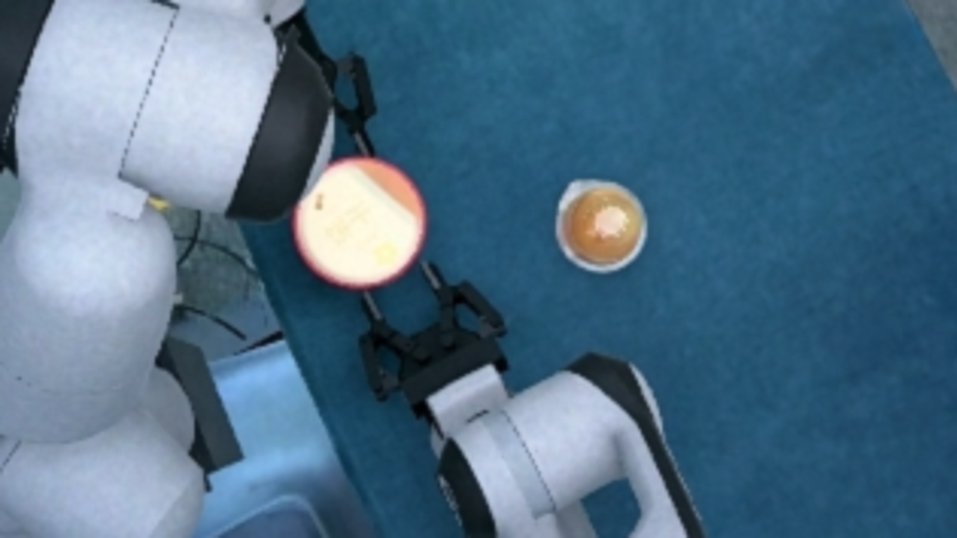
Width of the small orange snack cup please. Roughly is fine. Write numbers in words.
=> Nine centimetres
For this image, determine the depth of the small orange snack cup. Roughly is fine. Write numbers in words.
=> One hundred forty-two centimetres
